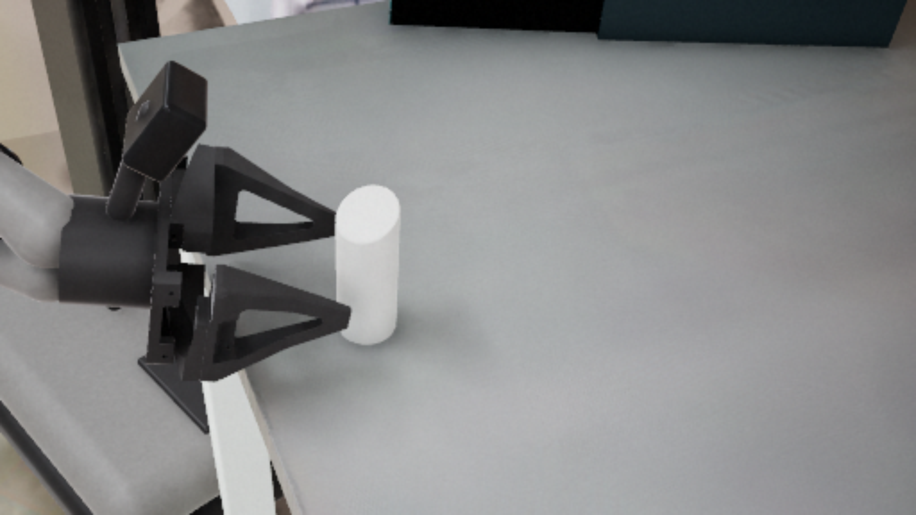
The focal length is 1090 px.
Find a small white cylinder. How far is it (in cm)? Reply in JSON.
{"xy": [371, 274], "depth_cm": 57.9}
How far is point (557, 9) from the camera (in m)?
0.872
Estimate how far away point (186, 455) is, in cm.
123.7
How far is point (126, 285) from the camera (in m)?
0.548
